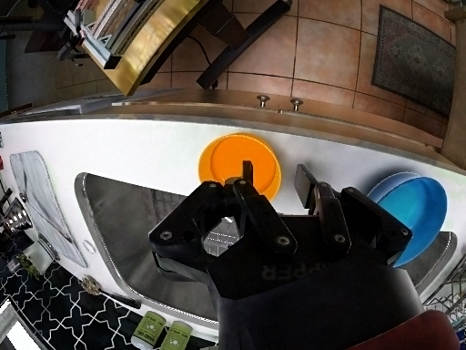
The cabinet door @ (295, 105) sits 31.1 centimeters from the gripper's fingertips.
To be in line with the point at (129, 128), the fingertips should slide 16.0 centimeters left.
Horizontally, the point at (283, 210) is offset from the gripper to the right.
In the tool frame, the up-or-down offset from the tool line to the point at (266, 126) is 3.0 centimeters up.
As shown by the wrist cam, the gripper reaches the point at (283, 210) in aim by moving down.
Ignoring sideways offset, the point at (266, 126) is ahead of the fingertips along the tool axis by 4.5 centimeters.
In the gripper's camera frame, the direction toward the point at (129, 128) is up.
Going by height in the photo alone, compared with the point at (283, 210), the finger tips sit higher.
